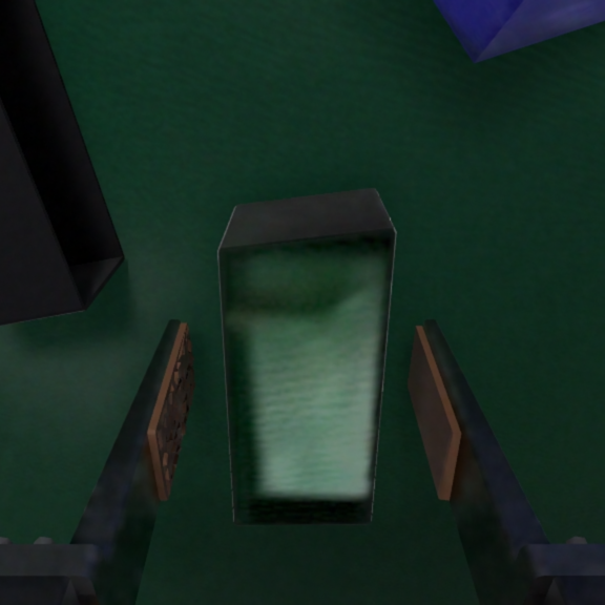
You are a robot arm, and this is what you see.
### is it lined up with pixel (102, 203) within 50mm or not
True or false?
False.

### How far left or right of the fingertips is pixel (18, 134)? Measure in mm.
Left 85mm.

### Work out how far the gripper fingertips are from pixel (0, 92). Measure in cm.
11.9cm.

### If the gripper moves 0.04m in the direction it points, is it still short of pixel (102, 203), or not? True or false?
False.

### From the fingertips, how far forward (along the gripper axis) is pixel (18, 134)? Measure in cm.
2.2cm.

